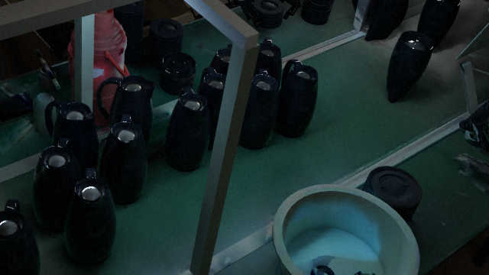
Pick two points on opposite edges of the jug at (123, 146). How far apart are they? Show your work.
Real size ≈ 25.0 cm
Edges: (123, 114), (123, 204)
Apparent size = 204 - 114 = 90 px
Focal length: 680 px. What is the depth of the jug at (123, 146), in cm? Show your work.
Depth = focal length × real size / apparent size = 680 × 25.0 / 90 = 188.9 cm
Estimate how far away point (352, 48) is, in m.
2.567
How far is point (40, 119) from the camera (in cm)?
193.0
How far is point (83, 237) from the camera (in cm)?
158.9
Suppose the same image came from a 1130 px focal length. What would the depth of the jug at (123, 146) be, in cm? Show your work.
Depth = focal length × real size / apparent size = 1130 × 25.0 / 90 = 313.9 cm
